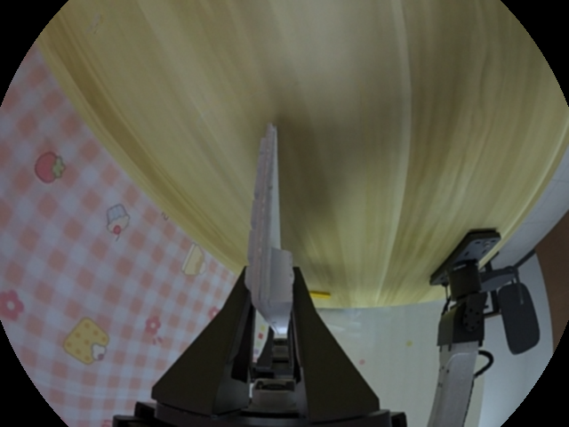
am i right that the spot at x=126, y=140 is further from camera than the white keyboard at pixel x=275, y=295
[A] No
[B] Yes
B
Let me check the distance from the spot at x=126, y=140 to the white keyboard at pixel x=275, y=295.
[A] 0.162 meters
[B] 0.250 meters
B
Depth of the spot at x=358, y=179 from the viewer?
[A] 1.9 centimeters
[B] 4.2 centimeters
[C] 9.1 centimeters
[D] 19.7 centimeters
D
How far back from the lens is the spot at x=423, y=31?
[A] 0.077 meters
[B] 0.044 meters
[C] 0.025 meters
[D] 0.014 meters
A
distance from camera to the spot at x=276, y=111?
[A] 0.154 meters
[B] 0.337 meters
A
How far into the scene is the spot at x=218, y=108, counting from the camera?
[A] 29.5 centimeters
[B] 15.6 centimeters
B
